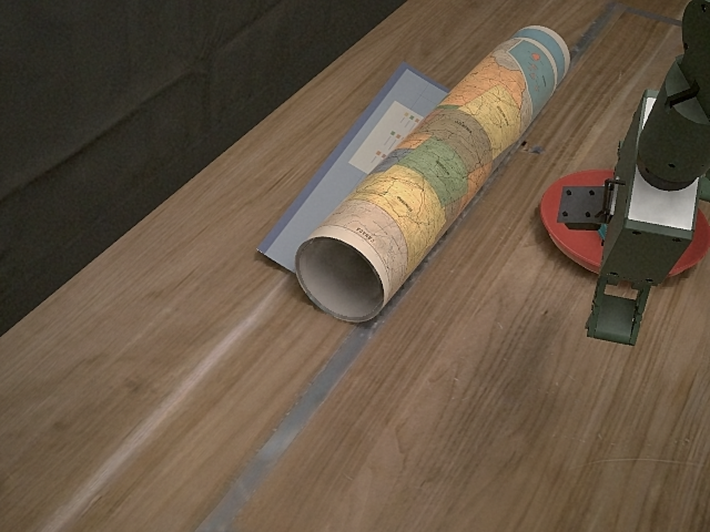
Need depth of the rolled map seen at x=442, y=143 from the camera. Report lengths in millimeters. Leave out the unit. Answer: 970
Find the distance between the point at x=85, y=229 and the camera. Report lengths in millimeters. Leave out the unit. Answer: 1036
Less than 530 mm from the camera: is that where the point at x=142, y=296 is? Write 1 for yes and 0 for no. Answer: 0
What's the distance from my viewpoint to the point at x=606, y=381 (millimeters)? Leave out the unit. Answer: 867
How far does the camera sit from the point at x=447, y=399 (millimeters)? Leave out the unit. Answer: 841
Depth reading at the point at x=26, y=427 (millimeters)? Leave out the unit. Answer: 793
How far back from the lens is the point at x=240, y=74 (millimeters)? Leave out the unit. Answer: 1207
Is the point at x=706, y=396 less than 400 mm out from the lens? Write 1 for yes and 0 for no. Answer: 0
